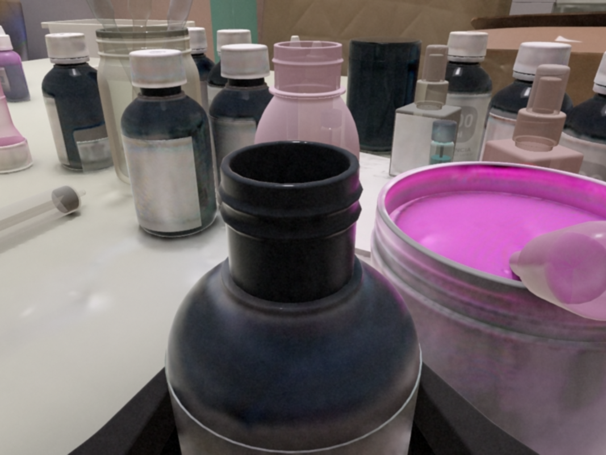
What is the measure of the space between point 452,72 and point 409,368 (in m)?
0.311

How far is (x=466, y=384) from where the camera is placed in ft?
0.405

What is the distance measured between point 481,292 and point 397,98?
0.987 feet

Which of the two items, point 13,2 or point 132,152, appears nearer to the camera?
point 132,152

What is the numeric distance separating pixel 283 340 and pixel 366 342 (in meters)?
0.013

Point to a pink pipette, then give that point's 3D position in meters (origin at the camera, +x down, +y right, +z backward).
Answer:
(591, 281), at (0.007, 0.038, -0.059)

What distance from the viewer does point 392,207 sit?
167mm

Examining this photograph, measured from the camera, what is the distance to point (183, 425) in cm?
7.6

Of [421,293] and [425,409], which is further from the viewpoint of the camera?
[421,293]

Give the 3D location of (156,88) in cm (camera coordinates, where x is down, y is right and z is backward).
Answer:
(-7.3, -7.7, -23.2)

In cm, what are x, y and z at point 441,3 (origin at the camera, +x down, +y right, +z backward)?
(-36.7, 22.7, -73.6)

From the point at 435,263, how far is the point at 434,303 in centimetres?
1.2

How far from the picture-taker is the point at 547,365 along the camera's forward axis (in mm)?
111

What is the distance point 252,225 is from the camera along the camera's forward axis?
0.214ft

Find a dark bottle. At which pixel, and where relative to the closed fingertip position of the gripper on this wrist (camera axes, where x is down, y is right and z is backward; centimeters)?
[278, 377], offset (-1.2, -0.1, 4.2)

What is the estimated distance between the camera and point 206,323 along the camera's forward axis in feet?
0.240

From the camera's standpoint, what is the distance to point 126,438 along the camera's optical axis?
6.9 centimetres

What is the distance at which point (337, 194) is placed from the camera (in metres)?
0.064

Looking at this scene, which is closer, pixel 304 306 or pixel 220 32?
pixel 304 306
